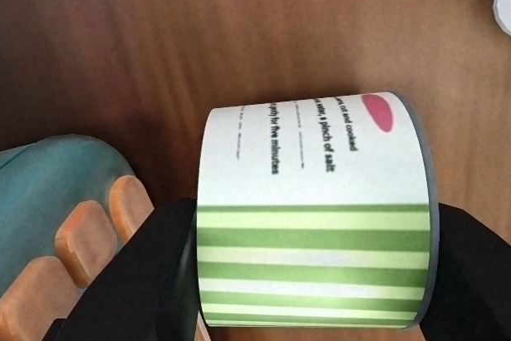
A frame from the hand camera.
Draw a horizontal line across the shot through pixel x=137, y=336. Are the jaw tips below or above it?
above

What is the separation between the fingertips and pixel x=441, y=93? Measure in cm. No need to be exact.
7 cm

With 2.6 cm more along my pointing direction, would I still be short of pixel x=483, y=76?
yes

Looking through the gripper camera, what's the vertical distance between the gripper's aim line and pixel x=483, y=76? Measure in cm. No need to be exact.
up: 3 cm

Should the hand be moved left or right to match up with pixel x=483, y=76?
right

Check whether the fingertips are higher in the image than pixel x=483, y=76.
no

